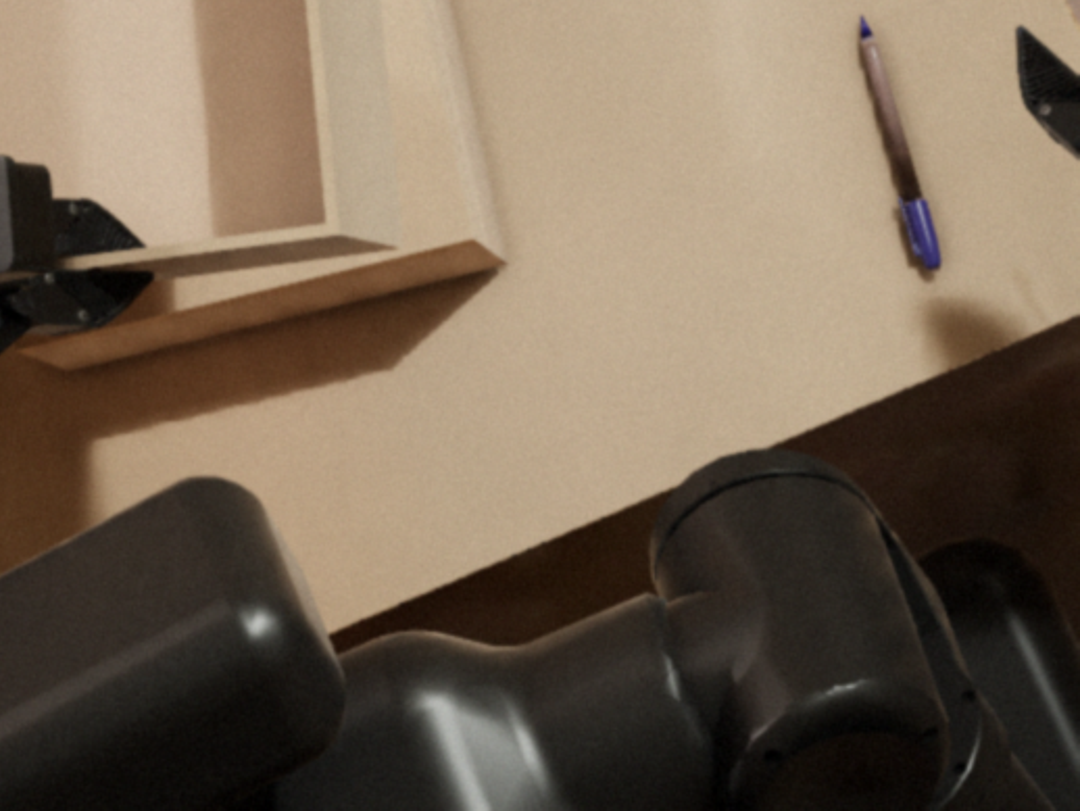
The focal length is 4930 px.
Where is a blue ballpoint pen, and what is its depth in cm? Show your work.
Position in the image: (922, 224)
Edge pixels: (861, 20), (933, 272)
Size in the image = sqrt((933 - 861)**2 + (272 - 20)**2) = 262 px
Real size ~ 13.2 cm
Distance from the camera = focal length * real size / size in the image = 4930 * 13.2 / 262 = 248.4 cm
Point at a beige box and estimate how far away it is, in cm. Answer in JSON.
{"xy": [424, 267], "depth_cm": 243.2}
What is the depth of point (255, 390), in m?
2.493
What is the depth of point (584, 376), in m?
2.464
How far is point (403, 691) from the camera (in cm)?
177.8
